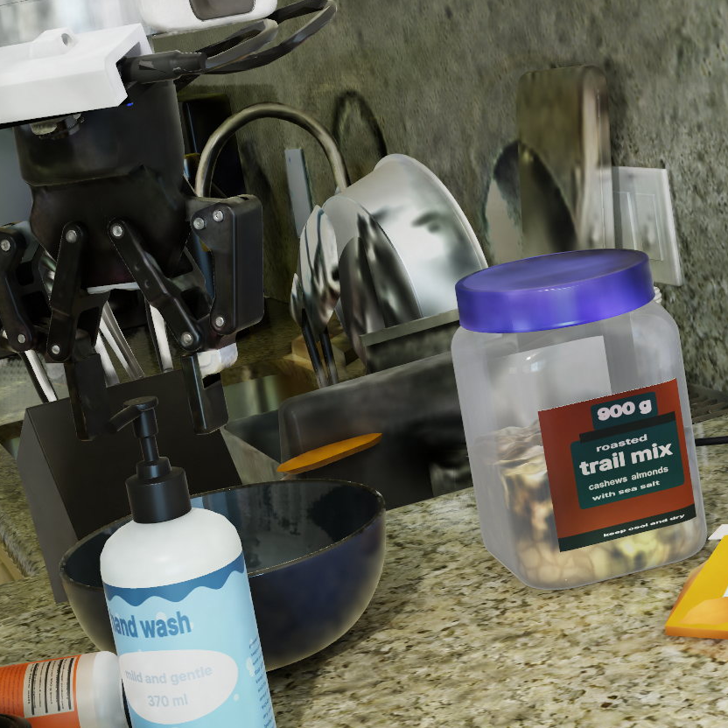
In this image, the depth of the spot at pixel (99, 411) is roughly 84 cm.
The segment joining the clear jar at (610, 507) and the white blue pump bottle at (202, 636) has a length of 29 cm.
The range offset of the clear jar at (610, 507) beyond the white blue pump bottle at (202, 636) is 19 cm.
The spot at pixel (461, 162) and the spot at pixel (144, 159) sit about 128 cm from each other.
In camera coordinates, the spot at pixel (144, 159) has a depth of 77 cm.
The spot at pixel (461, 162) and the spot at pixel (692, 491) differ in depth, and the closer of them is the spot at pixel (692, 491).
From where the picture was taken, the spot at pixel (554, 294) is about 98 cm away.
Depth-wise, of the spot at pixel (481, 241) and the spot at pixel (471, 493), the nearer is the spot at pixel (471, 493).
